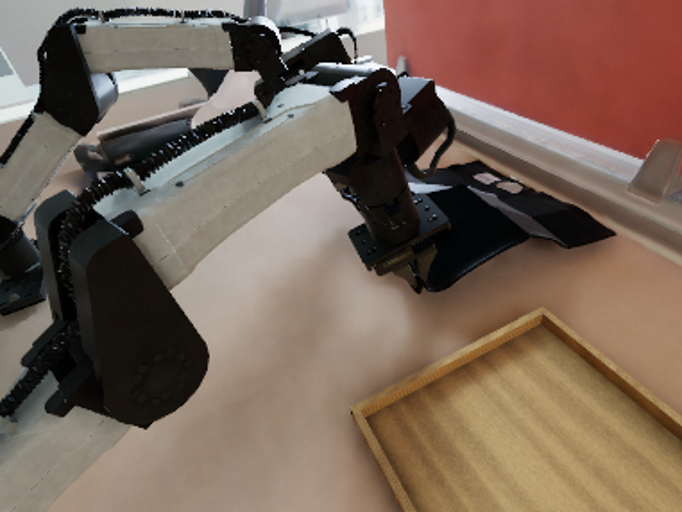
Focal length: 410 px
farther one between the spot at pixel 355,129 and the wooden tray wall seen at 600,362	the wooden tray wall seen at 600,362
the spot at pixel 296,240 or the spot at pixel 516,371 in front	the spot at pixel 516,371
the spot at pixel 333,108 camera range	29 cm
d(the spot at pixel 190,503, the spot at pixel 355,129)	37 cm
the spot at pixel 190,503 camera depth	39 cm
